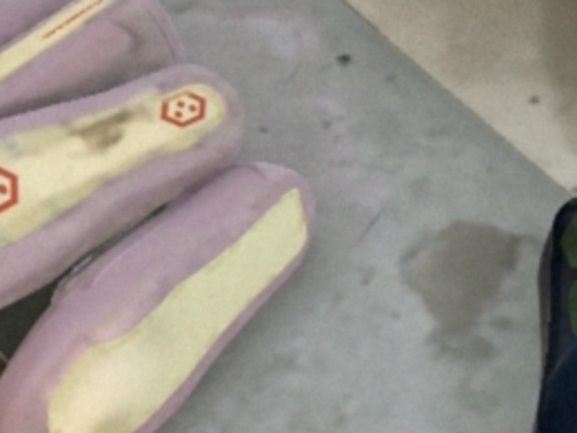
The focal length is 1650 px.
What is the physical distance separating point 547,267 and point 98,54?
0.894ft

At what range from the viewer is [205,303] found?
85.6 cm

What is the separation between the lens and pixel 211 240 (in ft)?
2.809

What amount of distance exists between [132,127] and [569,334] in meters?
0.259

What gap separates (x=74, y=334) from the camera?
2.595 ft

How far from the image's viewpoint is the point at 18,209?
854 millimetres

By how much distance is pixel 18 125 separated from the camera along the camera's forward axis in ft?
2.884

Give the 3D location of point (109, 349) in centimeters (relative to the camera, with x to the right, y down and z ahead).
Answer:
(-8.7, 6.5, 80.2)

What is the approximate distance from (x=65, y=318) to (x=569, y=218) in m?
0.280

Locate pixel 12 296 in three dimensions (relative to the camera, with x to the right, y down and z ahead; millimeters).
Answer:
(-144, 41, 854)

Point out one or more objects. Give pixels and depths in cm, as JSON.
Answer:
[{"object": "lilac shoe", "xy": [49, 429], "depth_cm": 78.8}]

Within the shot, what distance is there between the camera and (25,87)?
0.909m

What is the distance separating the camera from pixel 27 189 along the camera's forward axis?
86.1 centimetres

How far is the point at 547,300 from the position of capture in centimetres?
88.8
